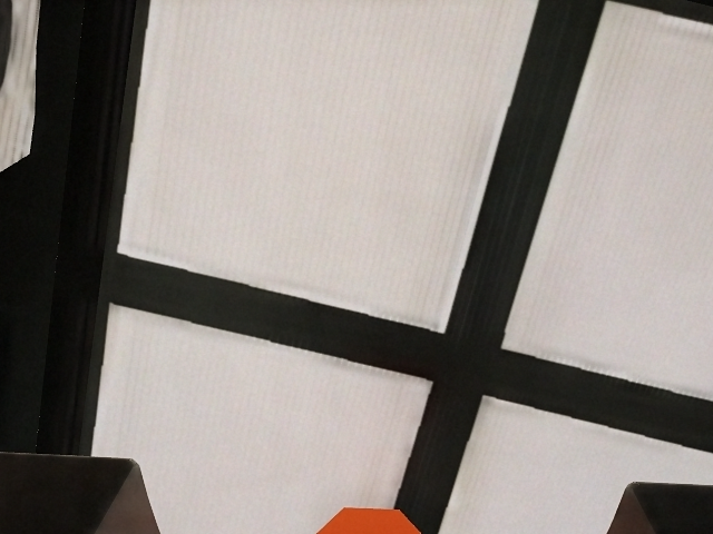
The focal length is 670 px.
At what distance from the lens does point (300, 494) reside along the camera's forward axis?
185 mm

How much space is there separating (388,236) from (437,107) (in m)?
0.03

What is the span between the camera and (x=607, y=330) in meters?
0.17

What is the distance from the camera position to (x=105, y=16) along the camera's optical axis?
0.15 metres

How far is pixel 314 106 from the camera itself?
154 millimetres

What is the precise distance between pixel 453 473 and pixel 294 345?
0.06m

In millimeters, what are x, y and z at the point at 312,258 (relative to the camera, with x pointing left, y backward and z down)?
(11, -165, -2)

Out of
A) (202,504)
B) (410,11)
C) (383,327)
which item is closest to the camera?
(410,11)

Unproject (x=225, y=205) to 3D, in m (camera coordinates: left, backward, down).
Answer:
(0.032, -0.162, -0.015)

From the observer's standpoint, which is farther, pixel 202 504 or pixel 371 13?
pixel 202 504

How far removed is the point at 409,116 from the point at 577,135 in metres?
0.04

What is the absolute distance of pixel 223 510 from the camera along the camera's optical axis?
0.620 feet

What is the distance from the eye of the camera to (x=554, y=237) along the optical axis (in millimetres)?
159

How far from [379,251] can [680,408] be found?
8.7 cm

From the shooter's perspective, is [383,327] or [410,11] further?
[383,327]

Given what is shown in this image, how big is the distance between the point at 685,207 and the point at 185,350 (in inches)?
5.05

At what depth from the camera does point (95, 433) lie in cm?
18.4

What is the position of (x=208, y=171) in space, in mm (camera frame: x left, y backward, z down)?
(36, -160, -23)

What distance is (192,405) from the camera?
18.0 centimetres

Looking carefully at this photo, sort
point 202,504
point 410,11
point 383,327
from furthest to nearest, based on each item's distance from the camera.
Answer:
point 202,504, point 383,327, point 410,11

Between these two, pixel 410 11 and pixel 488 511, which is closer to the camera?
pixel 410 11

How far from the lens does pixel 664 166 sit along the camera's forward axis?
0.15 m

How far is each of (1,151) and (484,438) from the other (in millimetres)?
141
